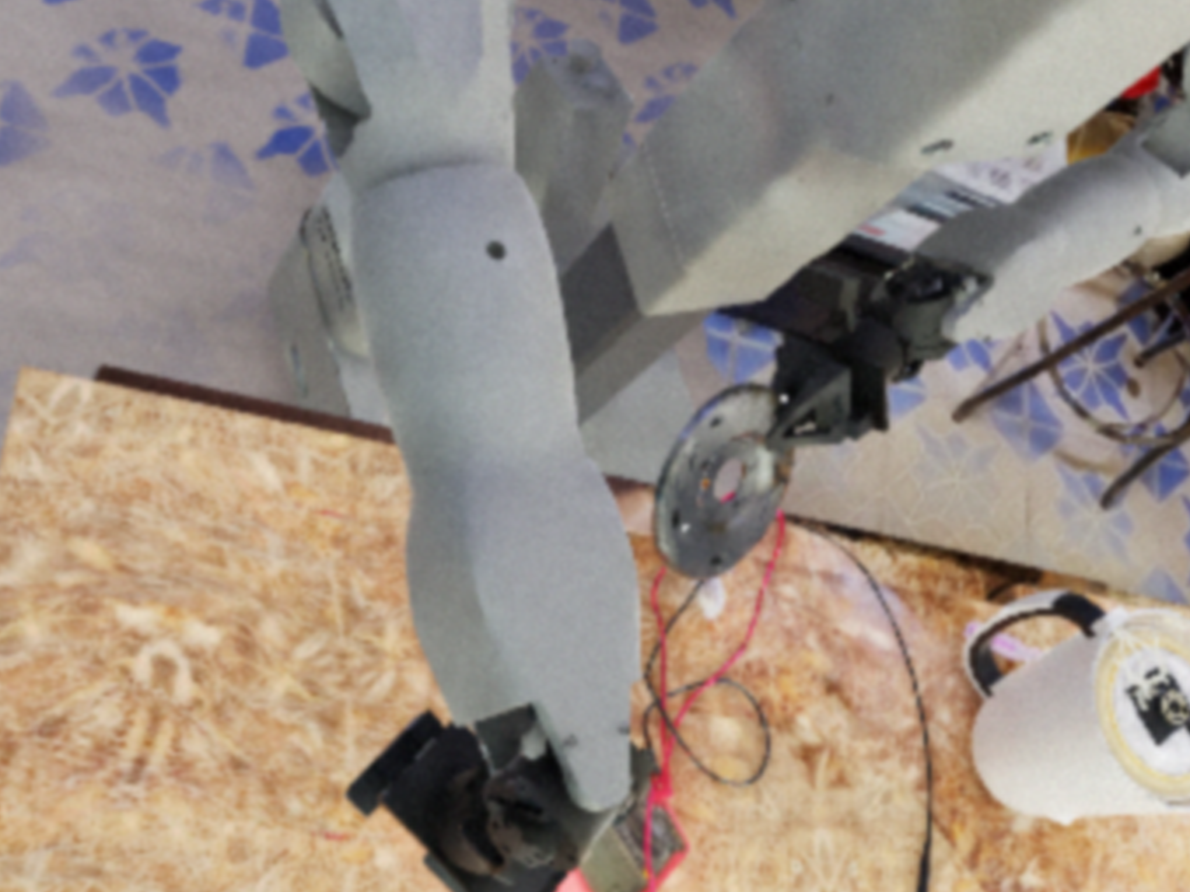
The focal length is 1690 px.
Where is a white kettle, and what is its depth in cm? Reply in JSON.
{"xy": [1167, 711], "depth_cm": 135.0}
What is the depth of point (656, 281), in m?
1.789
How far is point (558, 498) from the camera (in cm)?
84.1
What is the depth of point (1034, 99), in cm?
137.1
